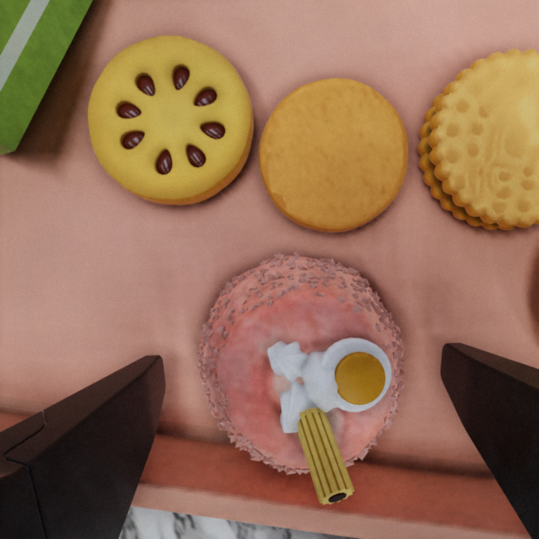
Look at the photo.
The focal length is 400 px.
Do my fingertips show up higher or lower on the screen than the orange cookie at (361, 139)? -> lower
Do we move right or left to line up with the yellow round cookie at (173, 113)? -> left
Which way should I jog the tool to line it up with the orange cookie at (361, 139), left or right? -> right
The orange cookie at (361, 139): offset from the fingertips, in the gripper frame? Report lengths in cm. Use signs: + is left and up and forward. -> (-1.7, 5.9, 2.1)
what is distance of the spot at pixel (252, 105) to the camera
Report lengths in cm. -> 11.9
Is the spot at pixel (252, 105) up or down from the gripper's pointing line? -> up
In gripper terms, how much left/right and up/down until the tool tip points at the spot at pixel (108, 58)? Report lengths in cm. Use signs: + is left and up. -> (5.6, 8.3)
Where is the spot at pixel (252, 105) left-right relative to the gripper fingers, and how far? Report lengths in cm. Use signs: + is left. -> 1.3
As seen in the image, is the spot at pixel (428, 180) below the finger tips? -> no
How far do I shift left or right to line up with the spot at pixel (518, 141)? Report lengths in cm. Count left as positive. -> -5.7
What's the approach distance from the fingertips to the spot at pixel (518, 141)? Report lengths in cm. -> 1.5
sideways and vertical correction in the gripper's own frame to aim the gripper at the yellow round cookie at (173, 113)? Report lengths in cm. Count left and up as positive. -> (3.5, 6.6)
